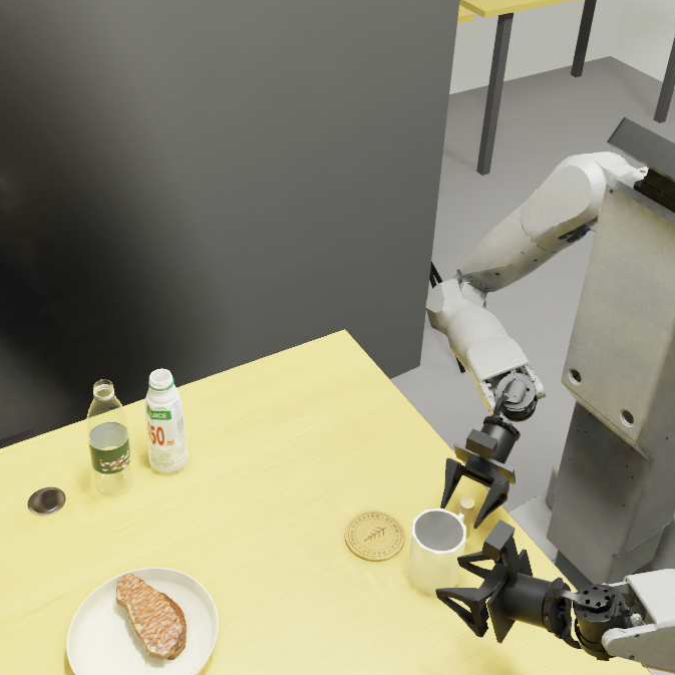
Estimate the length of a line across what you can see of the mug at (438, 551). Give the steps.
Actual span ≈ 12.9 cm
Edge pixels: (432, 594), (444, 509)
Span in pixels = sqrt((444 - 432)^2 + (594 - 509)^2) = 86 px
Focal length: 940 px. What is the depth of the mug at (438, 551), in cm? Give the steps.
Depth = focal length * actual span / span in pixels = 940 * 12.9 / 86 = 141.0 cm
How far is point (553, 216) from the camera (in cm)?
168.1
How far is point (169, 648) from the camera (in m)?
1.318
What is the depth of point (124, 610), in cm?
137.3
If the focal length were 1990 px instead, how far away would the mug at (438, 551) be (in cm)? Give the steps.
Depth = focal length * actual span / span in pixels = 1990 * 12.9 / 86 = 298.5 cm
